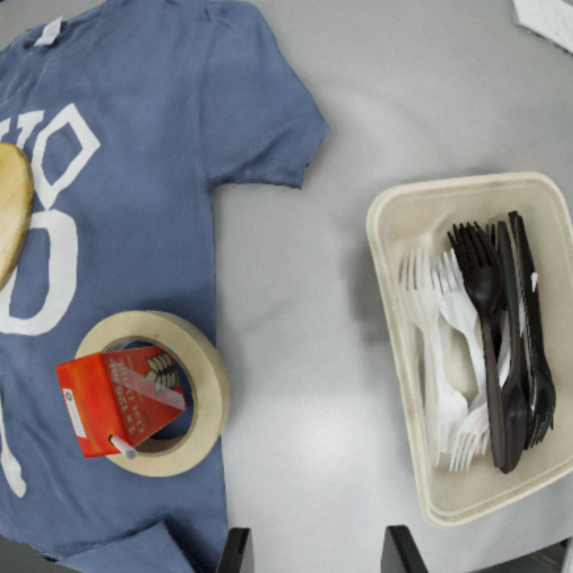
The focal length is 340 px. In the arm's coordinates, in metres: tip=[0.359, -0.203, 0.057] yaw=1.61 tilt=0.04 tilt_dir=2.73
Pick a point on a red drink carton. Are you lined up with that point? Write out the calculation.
Red drink carton: pixel (129, 402)
Where the gripper would land: (307, 421)
Offset right in the image ≈ -0.090 m
Offset up in the image ≈ 0.031 m
Image right, in the arm's axes = (cos(yaw), sin(yaw)) = (cos(1.61), sin(1.61)) = (-0.039, 0.999)
Image up, in the arm's axes = (-sin(yaw), cos(yaw)) = (-0.999, -0.039)
Move = offset right * image right + offset up * image up = -0.090 * (-0.039, 0.999) + 0.031 * (-0.999, -0.039) = (-0.027, -0.091) m
Goal = tip + move = (0.359, -0.203) + (-0.027, -0.091) = (0.332, -0.294) m
Distance to move = sqrt((-0.027)^2 + (-0.091)^2) = 0.095 m
Lined up (within 0.02 m)? 0.095 >= 0.02, so no
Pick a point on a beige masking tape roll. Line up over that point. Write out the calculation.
Beige masking tape roll: pixel (177, 451)
Where the gripper would land: (307, 421)
Offset right in the image ≈ -0.085 m
Offset up in the image ≈ -0.014 m
Image right, in the arm's axes = (cos(yaw), sin(yaw)) = (cos(1.61), sin(1.61)) = (-0.039, 0.999)
Image up, in the arm's axes = (-sin(yaw), cos(yaw)) = (-0.999, -0.039)
Move = offset right * image right + offset up * image up = -0.085 * (-0.039, 0.999) + (-0.014) * (-0.999, -0.039) = (0.017, -0.084) m
Goal = tip + move = (0.359, -0.203) + (0.017, -0.084) = (0.376, -0.287) m
Distance to move = sqrt(0.017^2 + (-0.084)^2) = 0.086 m
Already lined up (within 0.02 m)? 0.086 >= 0.02, so no
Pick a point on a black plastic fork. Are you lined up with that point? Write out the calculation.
Black plastic fork: pixel (485, 293)
Where the gripper would land: (307, 421)
Offset right in the image ≈ 0.116 m
Offset up in the image ≈ 0.088 m
Image right, in the arm's axes = (cos(yaw), sin(yaw)) = (cos(1.61), sin(1.61)) = (-0.039, 0.999)
Image up, in the arm's axes = (-sin(yaw), cos(yaw)) = (-0.999, -0.039)
Move = offset right * image right + offset up * image up = 0.116 * (-0.039, 0.999) + 0.088 * (-0.999, -0.039) = (-0.092, 0.112) m
Goal = tip + move = (0.359, -0.203) + (-0.092, 0.112) = (0.267, -0.091) m
Distance to move = sqrt((-0.092)^2 + 0.112^2) = 0.145 m
Lined up (within 0.02 m)? 0.145 >= 0.02, so no
